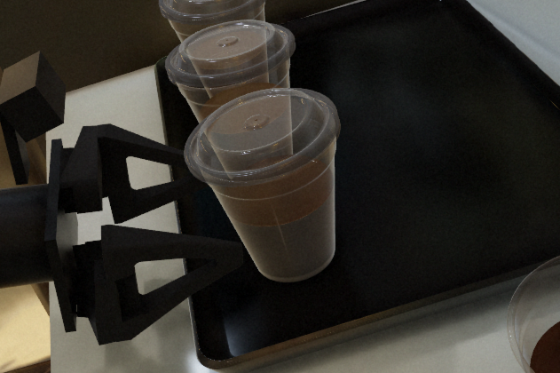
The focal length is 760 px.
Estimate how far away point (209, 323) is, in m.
0.468
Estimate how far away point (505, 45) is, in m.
0.649
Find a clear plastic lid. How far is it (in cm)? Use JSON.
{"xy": [211, 57], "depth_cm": 51.6}
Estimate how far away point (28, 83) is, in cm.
37.3
